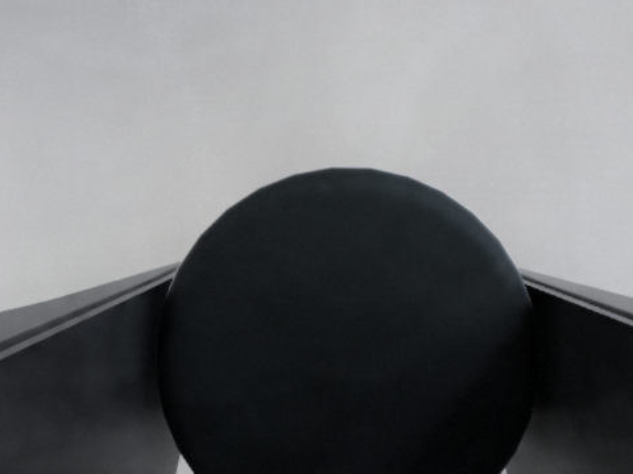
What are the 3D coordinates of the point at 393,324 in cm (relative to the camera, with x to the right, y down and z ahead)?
(0.8, 0.9, 7.1)

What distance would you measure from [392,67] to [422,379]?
0.110m

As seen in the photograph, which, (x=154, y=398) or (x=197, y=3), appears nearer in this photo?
(x=154, y=398)

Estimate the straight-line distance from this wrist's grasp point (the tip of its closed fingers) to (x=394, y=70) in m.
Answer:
0.082

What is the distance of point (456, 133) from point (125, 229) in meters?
0.083

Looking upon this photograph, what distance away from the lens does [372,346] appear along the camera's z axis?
71mm

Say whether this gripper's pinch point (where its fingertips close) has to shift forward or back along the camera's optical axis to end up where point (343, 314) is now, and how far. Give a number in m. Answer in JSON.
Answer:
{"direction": "back", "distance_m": 0.030}

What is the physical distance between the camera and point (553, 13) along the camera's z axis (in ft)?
0.528

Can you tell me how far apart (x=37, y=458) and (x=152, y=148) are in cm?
12.7

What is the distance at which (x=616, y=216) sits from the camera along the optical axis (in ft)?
0.516

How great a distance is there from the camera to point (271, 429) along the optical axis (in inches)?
2.81

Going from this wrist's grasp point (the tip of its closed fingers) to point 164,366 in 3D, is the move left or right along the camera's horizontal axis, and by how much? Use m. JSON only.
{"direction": "left", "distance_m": 0.018}

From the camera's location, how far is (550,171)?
0.161 m

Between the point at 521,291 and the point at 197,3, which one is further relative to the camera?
the point at 197,3

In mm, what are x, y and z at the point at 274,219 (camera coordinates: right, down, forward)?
(-4, -2, 71)

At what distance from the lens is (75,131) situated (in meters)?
0.167

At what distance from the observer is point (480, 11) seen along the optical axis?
16.3 centimetres

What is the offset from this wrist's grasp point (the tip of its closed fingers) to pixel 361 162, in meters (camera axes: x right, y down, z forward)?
(0.009, -0.025, 0.065)

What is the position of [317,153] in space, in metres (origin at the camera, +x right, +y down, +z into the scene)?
(0.000, -0.020, 0.166)

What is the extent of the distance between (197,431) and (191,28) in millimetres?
120

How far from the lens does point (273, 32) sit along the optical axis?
166mm

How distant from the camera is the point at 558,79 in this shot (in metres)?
0.161

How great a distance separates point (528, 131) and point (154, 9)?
95 mm

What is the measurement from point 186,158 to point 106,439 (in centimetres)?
11.3

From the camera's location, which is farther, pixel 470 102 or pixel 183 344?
pixel 470 102
